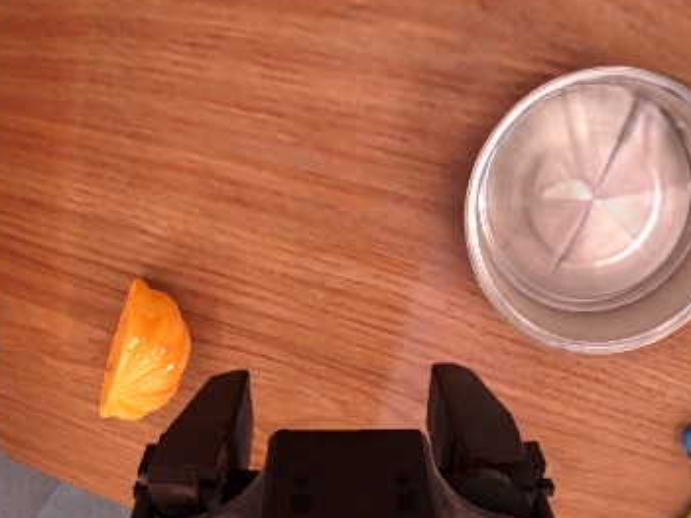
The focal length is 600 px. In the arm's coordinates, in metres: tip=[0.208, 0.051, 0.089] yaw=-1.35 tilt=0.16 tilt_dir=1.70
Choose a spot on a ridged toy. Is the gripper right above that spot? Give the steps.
Ridged toy: at (152, 339)
Where the gripper would land: (363, 295)
Offset right in the image: about -0.074 m
Offset up in the image: about -0.006 m
Image right, in the arm's axes = (cos(yaw), sin(yaw)) = (cos(-1.35), sin(-1.35)) = (0.219, -0.976)
Image up, in the arm's axes = (-sin(yaw), cos(yaw)) = (0.976, 0.219)
Move = offset right * image right + offset up * image up = -0.074 * (0.219, -0.976) + (-0.006) * (0.976, 0.219) = (-0.022, 0.071) m
Target = tip + move = (0.208, 0.051) + (-0.022, 0.071) = (0.186, 0.122) m
Length of the move = sqrt((-0.022)^2 + 0.071^2) = 0.074 m
Lined up (within 0.02 m)? 0.074 >= 0.02, so no
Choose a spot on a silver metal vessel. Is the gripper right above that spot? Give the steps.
Silver metal vessel: at (636, 172)
Where the gripper would land: (363, 295)
Offset right in the image: about 0.100 m
Offset up in the image: about 0.058 m
Image right, in the arm's axes = (cos(yaw), sin(yaw)) = (cos(-1.35), sin(-1.35)) = (0.219, -0.976)
Image up, in the arm's axes = (-sin(yaw), cos(yaw)) = (0.976, 0.219)
Move = offset right * image right + offset up * image up = 0.100 * (0.219, -0.976) + 0.058 * (0.976, 0.219) = (0.079, -0.085) m
Target = tip + move = (0.208, 0.051) + (0.079, -0.085) = (0.287, -0.034) m
Length of the move = sqrt(0.079^2 + (-0.085)^2) = 0.116 m
Lined up (within 0.02 m)? 0.116 >= 0.02, so no
